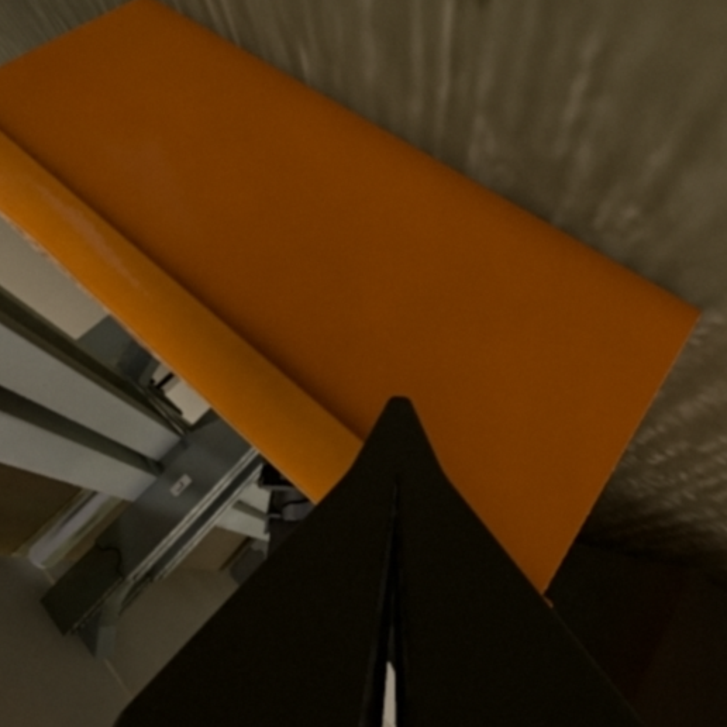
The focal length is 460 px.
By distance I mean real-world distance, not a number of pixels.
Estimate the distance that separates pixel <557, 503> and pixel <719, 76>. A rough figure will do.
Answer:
14 centimetres.
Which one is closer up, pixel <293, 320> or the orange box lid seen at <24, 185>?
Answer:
Pixel <293, 320>.
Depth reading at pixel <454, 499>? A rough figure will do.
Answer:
7 centimetres.
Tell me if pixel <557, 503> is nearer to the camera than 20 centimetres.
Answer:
Yes.
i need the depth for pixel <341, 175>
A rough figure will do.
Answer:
22 centimetres.
